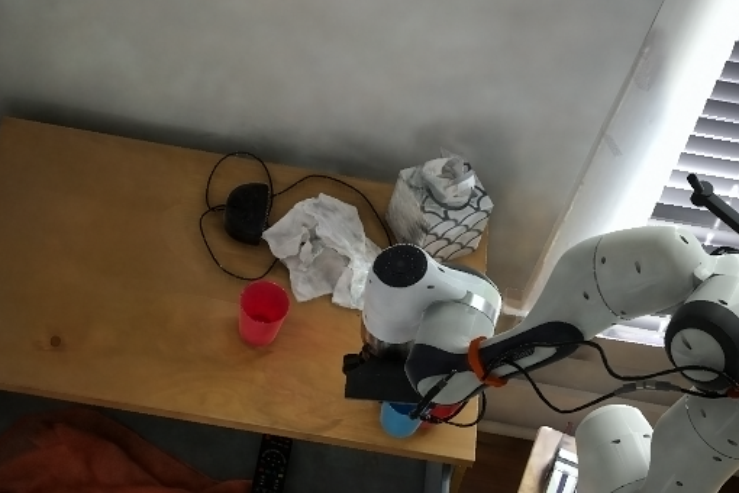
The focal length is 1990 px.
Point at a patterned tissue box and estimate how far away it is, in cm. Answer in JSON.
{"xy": [426, 192], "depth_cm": 309.3}
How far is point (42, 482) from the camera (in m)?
3.066
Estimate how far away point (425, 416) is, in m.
2.654
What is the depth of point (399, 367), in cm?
268.6
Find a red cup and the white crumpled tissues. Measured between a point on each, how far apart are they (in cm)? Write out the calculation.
Red cup: at (264, 299), depth ≈ 303.7 cm
White crumpled tissues: at (332, 245), depth ≈ 308.6 cm
Offset across the image ≈ 13.1 cm
Depth offset = 308.6 - 303.7 = 4.9 cm
Distance = √(offset across the image² + depth offset²) = √(13.1² + 4.9²) = 14.0 cm
